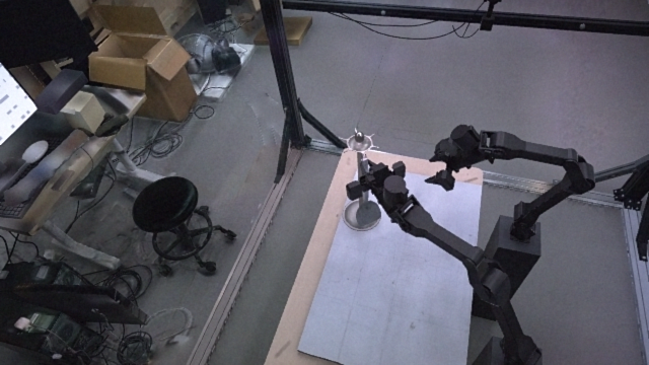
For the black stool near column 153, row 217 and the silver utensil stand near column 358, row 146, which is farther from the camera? black stool
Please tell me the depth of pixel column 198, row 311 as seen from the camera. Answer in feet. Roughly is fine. 7
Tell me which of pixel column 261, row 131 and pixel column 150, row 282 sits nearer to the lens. pixel column 150, row 282
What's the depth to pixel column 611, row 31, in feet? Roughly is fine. 5
